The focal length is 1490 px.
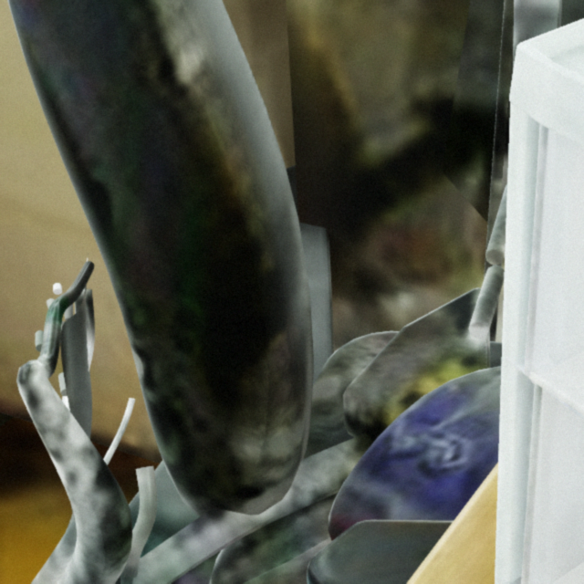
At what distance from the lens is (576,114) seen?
0.354 meters

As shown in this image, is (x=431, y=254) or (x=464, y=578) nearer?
(x=464, y=578)

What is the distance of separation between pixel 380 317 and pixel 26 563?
54.4cm

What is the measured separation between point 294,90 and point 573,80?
55.69 inches

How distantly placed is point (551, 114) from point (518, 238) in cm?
4.4

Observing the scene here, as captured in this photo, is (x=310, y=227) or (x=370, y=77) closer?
(x=370, y=77)

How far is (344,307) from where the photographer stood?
1.864 meters

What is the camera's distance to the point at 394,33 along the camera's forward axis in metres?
1.647

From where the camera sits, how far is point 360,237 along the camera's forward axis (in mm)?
1800

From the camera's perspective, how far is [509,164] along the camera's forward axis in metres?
0.388

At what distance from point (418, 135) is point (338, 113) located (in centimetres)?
10.5

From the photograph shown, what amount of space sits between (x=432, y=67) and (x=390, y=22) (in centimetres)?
6.9

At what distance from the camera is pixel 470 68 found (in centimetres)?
150.2

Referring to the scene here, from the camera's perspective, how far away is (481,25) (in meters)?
1.473

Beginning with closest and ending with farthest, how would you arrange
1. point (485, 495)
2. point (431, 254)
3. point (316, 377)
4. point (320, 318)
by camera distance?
point (485, 495), point (316, 377), point (320, 318), point (431, 254)

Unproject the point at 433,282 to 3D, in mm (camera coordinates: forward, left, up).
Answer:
(1774, -169, 11)

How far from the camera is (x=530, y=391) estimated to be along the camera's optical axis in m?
0.420

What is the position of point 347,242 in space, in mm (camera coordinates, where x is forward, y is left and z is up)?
(1815, -67, 61)

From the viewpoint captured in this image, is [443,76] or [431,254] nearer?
[443,76]

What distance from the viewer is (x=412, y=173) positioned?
171.9cm

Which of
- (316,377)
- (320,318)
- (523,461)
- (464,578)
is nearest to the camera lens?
(523,461)

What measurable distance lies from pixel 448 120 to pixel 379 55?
0.108 meters

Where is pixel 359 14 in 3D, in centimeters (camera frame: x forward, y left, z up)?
(165.9, -7.6, 31.0)
